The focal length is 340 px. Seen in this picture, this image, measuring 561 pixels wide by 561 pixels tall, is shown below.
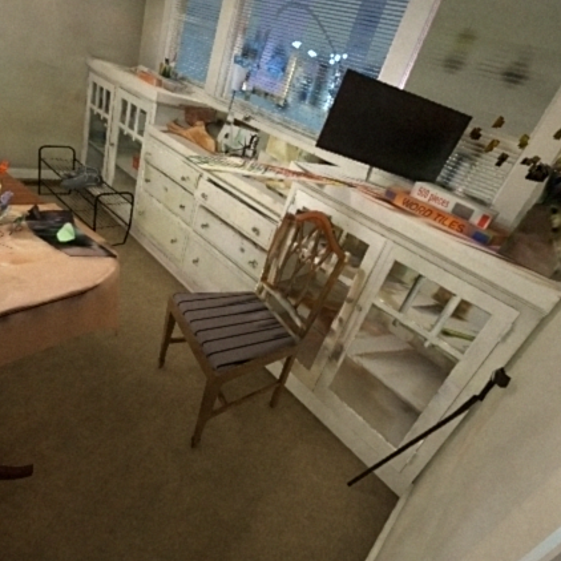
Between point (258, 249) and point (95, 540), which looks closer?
point (95, 540)

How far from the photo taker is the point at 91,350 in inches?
65.95

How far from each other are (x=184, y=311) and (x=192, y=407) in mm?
470

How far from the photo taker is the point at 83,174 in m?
2.387

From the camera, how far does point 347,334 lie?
1545mm

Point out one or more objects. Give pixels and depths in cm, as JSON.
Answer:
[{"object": "drawer", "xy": [148, 221], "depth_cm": 251.1}, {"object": "cupboard door", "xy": [396, 327], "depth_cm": 139.5}, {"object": "chair", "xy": [220, 323], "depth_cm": 142.8}]

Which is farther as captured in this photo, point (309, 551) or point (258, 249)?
point (258, 249)

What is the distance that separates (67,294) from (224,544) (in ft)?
3.211

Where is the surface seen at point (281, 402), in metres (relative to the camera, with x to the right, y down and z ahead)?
(0.008, 0.600, 1.782)

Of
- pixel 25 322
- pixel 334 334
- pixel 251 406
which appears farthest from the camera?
pixel 251 406

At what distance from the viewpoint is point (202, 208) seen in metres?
2.083

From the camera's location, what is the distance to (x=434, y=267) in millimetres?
1245

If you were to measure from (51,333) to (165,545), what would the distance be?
2.646 ft

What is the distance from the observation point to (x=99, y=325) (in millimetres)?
937

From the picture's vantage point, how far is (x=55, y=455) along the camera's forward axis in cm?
126.5

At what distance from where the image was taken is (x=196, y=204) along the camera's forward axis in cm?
213.2

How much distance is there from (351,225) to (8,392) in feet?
4.972

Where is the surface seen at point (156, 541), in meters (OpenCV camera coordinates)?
(-0.390, 0.816, 1.158)
